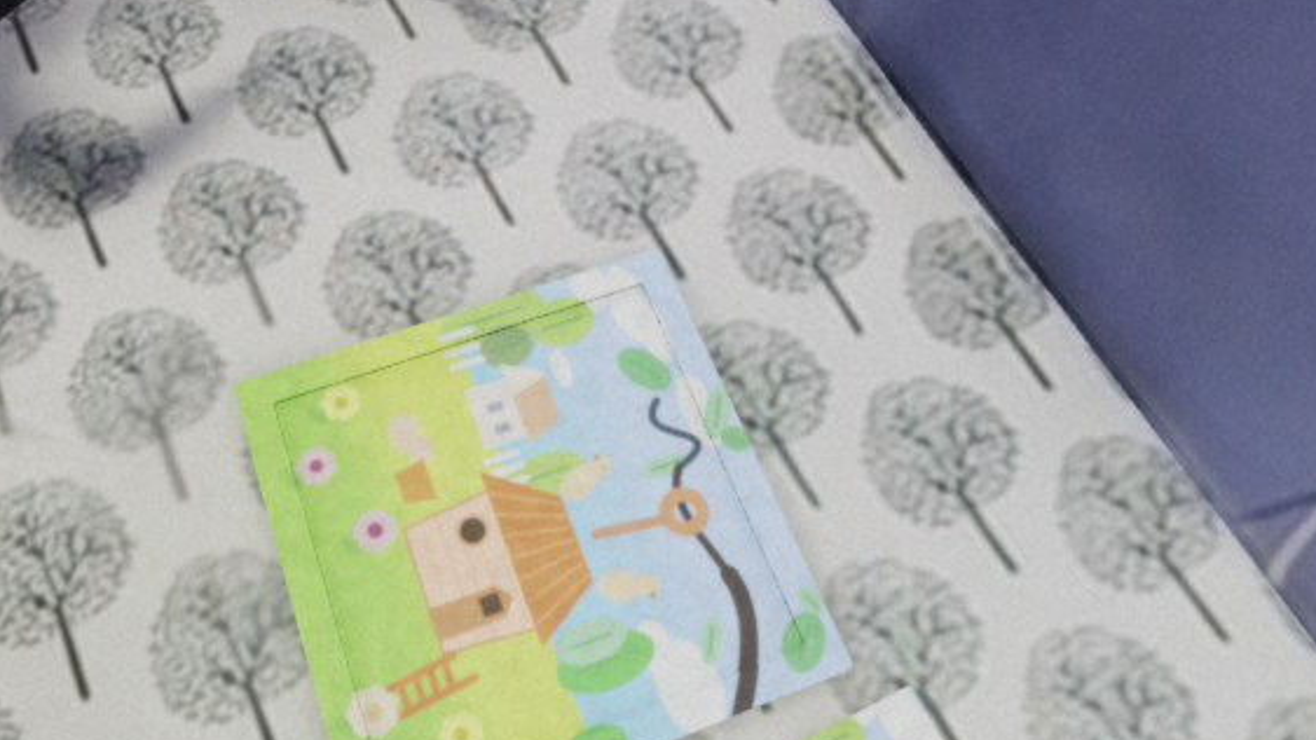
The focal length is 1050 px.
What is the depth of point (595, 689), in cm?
30.1
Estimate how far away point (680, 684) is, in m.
0.302
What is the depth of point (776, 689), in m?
0.299
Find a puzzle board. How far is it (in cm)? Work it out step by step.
Location: (521, 530)
Edge pixels: (297, 624), (749, 444)
Apparent span = √((749 − 297)² + (624 − 444)²) = 487 px
Physical span ≈ 14.7 cm
Distance from the camera = focal length × physical span / apparent span = 1050 × 14.7 / 487 = 31.7 cm
